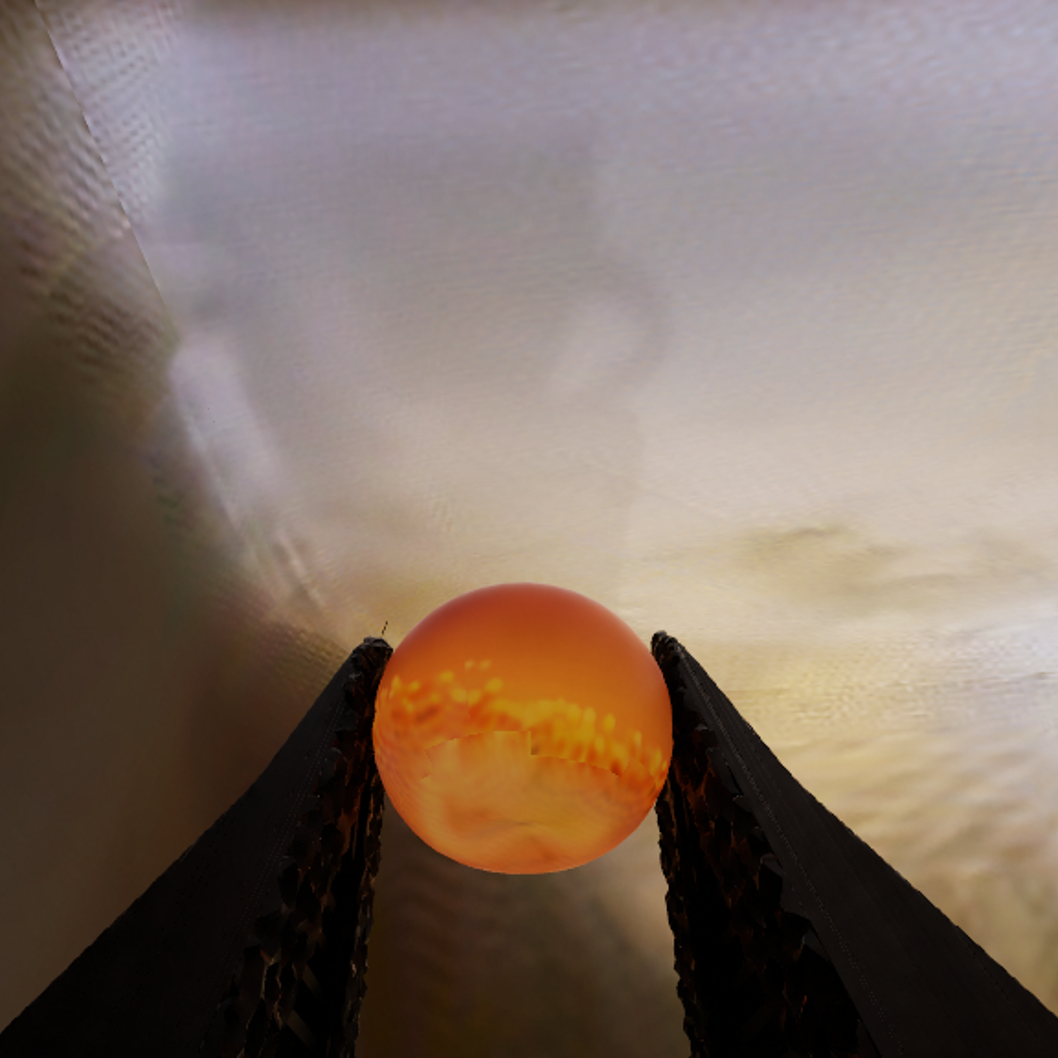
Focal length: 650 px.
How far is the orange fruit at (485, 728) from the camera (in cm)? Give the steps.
Real span ≈ 4.1 cm
Endpoints: (372, 728), (672, 728)
Span in the image = 672 − 372 = 300 px
Depth = focal length × real span / span in the image = 650 × 4.1 / 300 = 8.9 cm
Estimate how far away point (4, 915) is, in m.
0.098
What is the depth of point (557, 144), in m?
0.112
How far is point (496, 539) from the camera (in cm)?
17.5
